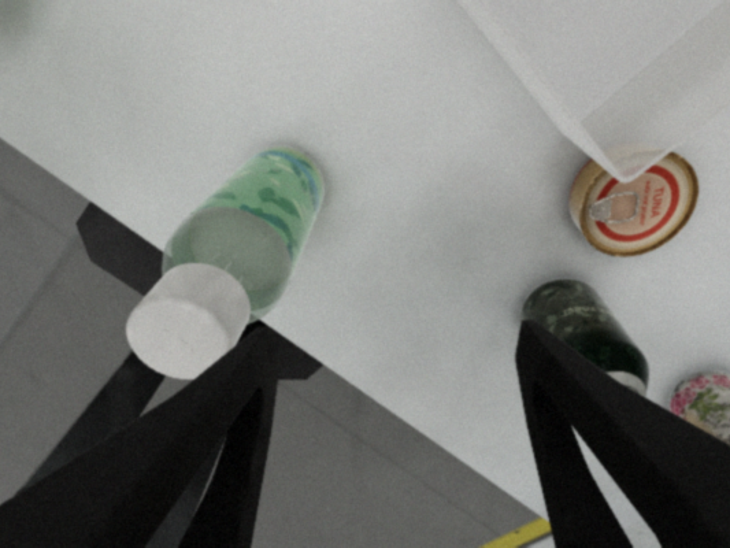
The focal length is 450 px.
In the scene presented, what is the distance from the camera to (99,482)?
5.9cm

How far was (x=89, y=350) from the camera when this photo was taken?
1.437 meters

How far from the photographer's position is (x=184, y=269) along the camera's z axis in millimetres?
177

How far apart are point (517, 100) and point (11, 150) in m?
1.285

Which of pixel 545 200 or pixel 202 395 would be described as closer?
pixel 202 395

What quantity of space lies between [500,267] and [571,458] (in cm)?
26.9

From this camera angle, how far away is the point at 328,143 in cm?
31.0

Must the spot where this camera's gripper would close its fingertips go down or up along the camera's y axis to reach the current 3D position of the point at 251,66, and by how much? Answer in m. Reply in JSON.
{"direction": "up", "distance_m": 0.150}

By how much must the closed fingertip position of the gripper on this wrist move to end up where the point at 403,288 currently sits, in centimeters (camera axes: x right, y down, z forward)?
(2.4, -0.6, 25.1)

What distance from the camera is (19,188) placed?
1179 mm

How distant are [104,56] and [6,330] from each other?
4.876 feet

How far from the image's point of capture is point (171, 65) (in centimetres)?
29.3

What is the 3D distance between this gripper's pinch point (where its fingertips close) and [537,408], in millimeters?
37

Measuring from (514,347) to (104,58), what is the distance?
0.372 m

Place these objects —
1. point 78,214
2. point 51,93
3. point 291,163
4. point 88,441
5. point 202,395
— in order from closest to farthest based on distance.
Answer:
point 202,395, point 291,163, point 51,93, point 88,441, point 78,214

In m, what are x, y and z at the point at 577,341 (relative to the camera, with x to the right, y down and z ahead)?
(0.137, 0.044, 0.280)

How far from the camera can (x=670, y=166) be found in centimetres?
27.6

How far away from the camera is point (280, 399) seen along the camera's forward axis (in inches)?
58.90

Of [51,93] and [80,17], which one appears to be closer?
[80,17]

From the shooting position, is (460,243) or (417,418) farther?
(417,418)

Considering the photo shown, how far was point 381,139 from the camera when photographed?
0.306 meters

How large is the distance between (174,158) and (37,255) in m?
1.219

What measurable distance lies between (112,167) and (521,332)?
32.4cm

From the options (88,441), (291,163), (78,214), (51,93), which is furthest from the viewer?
(78,214)

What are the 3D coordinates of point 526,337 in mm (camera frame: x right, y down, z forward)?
(38, 15, 104)

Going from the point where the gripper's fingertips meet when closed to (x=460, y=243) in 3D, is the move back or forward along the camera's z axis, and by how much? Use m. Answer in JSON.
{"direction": "forward", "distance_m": 0.227}

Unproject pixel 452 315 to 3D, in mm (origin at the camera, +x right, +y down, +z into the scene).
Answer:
(75, 35, 375)
